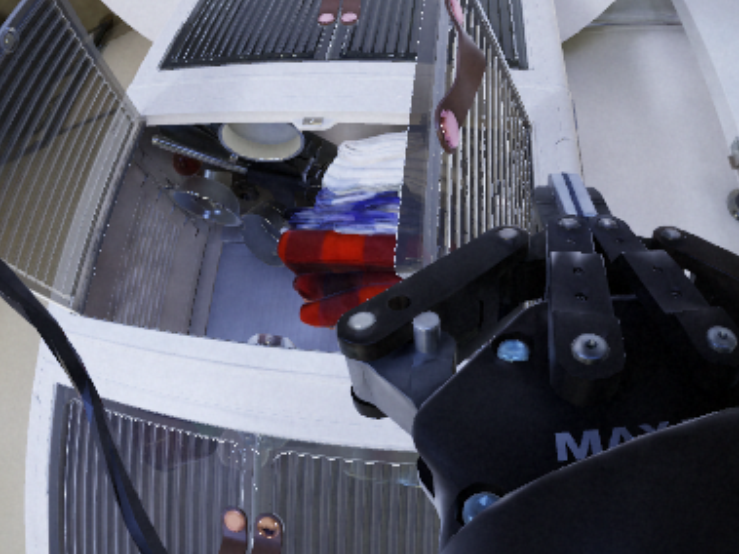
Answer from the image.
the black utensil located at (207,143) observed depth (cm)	46.1
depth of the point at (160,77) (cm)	42.0
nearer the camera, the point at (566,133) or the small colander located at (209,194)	point at (566,133)
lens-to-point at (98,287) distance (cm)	42.3
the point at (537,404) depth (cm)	7.0
